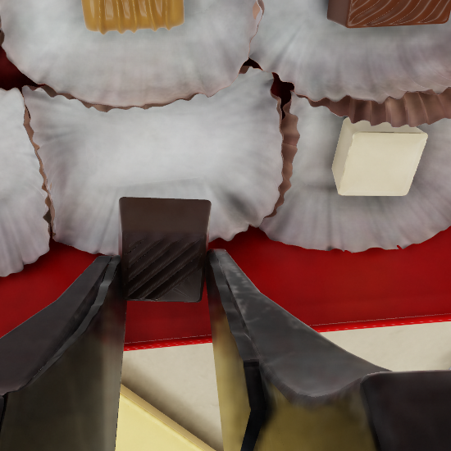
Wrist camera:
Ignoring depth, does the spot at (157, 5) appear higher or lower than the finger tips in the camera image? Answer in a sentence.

The spot at (157, 5) is higher in the camera image.

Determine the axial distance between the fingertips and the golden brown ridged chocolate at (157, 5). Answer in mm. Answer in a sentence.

For the fingertips to be even with the golden brown ridged chocolate at (157, 5), the arm must advance 55 millimetres.

